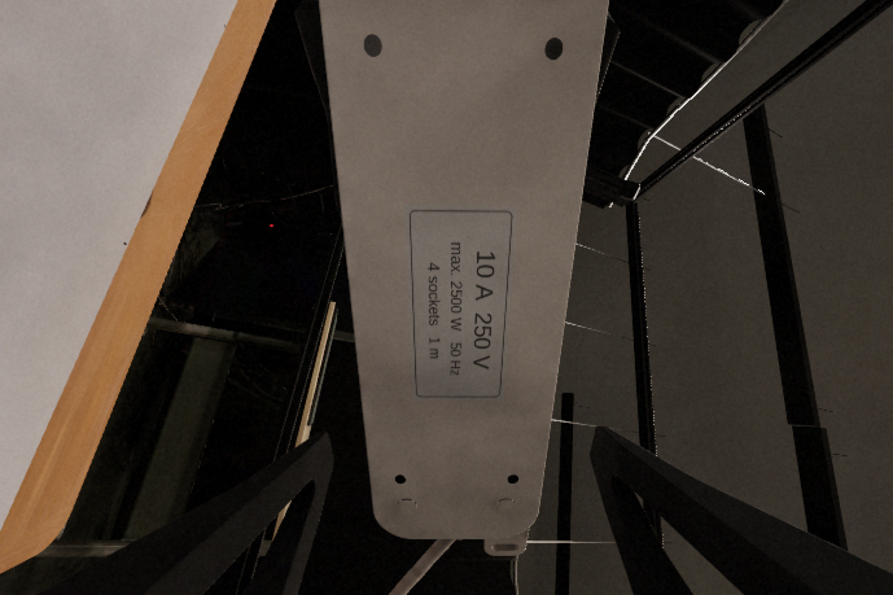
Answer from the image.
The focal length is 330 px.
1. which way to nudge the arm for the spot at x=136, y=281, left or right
left
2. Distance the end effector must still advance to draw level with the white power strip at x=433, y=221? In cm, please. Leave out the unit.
1.4
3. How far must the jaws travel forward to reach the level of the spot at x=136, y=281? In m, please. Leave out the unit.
0.165
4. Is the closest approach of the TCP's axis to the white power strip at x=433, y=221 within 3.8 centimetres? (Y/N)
N
